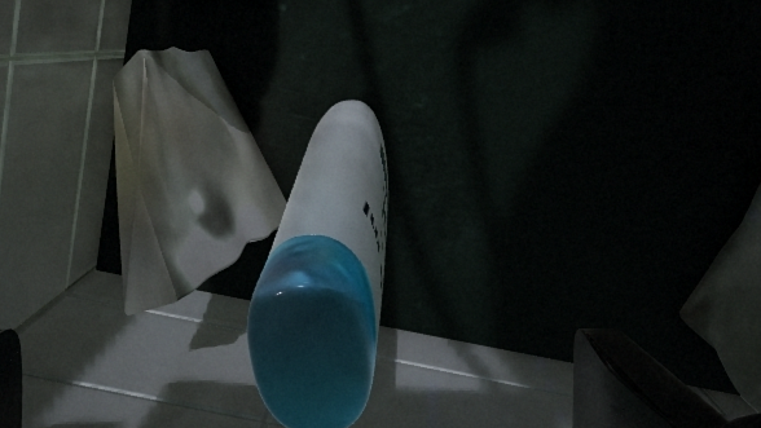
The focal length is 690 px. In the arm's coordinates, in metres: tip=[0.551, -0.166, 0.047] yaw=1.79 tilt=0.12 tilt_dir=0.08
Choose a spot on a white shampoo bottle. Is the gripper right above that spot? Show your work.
White shampoo bottle: at (357, 215)
Where the gripper would land: (318, 313)
Offset right in the image ≈ 0.006 m
Offset up in the image ≈ 0.008 m
Image right, in the arm's axes = (cos(yaw), sin(yaw)) = (cos(1.79), sin(1.79)) = (-0.217, 0.976)
Image up, in the arm's axes = (-sin(yaw), cos(yaw)) = (-0.976, -0.217)
Move = offset right × image right + offset up × image up = 0.006 × (-0.217, 0.976) + 0.008 × (-0.976, -0.217) = (-0.009, 0.004) m
New position = tip + move = (0.551, -0.166) + (-0.009, 0.004) = (0.542, -0.162) m
Distance to move = √((-0.009)² + 0.004²) = 0.010 m
Lined up (within 0.02 m)? 0.010 < 0.02, so yes
